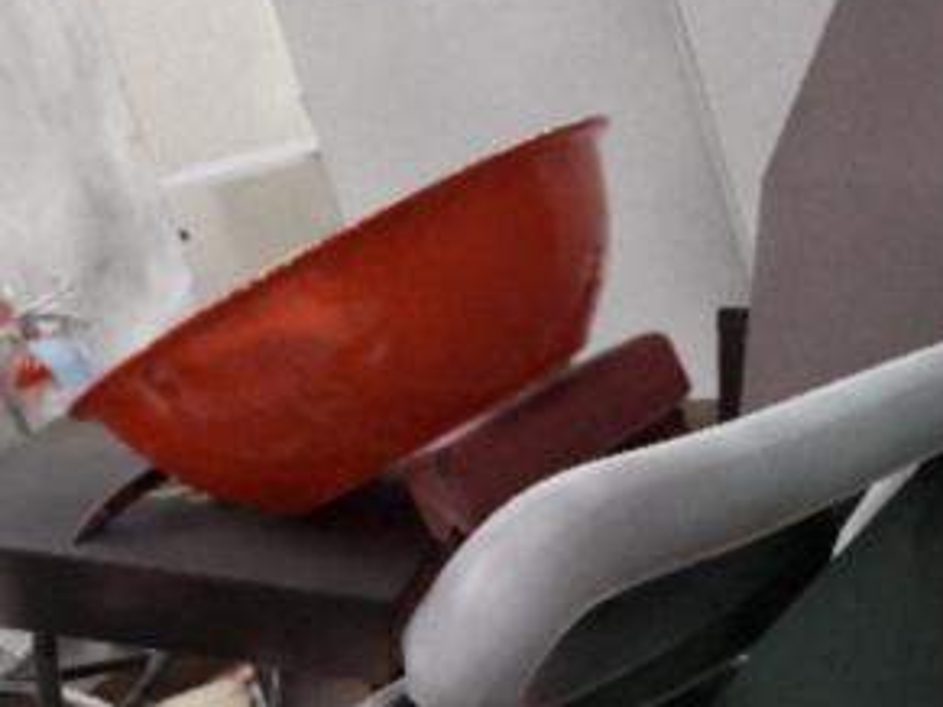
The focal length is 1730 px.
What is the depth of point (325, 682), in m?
0.423
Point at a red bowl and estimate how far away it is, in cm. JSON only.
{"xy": [484, 267], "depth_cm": 40.8}
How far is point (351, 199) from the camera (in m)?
1.686
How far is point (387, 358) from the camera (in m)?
0.400
